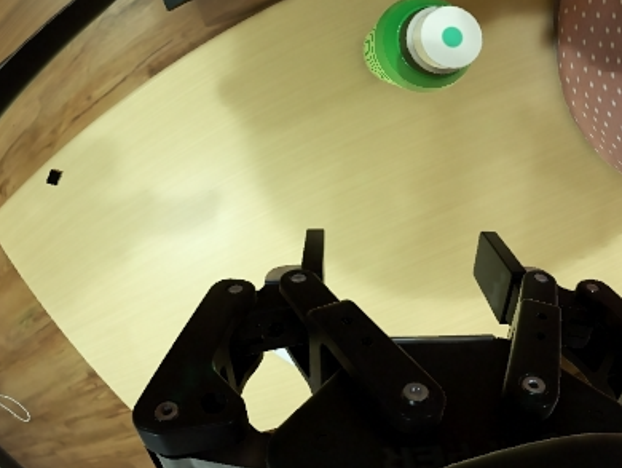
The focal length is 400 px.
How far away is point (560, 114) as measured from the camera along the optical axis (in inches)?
14.28

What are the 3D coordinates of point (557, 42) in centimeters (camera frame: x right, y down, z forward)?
(24.5, -20.2, 32.7)

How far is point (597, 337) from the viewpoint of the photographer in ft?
0.37

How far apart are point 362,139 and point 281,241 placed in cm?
14.2

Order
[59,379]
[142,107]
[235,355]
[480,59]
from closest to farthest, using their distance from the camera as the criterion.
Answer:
[235,355], [480,59], [142,107], [59,379]

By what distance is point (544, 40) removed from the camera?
1.097ft

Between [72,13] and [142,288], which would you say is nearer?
[72,13]

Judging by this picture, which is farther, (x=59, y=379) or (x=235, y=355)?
(x=59, y=379)

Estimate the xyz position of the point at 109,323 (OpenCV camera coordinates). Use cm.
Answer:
(-28.6, 12.0, 51.3)

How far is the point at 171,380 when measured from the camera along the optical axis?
0.08m

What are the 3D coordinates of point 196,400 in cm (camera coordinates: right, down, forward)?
(-2.4, 3.3, 7.6)

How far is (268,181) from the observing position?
41.9 cm

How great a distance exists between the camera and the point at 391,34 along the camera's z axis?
0.20 metres

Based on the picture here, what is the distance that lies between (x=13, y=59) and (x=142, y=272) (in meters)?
0.47

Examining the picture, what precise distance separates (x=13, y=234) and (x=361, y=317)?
57.2cm

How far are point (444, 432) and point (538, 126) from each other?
40.1 centimetres

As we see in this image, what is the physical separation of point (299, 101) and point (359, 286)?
21.8cm

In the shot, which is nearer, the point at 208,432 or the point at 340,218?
the point at 208,432

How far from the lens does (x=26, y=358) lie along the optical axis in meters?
1.19

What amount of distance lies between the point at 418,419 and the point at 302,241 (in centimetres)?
38.0

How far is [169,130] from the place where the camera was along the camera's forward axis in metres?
0.40

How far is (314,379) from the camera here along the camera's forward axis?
107 mm

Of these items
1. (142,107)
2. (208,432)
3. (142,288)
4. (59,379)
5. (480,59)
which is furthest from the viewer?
(59,379)
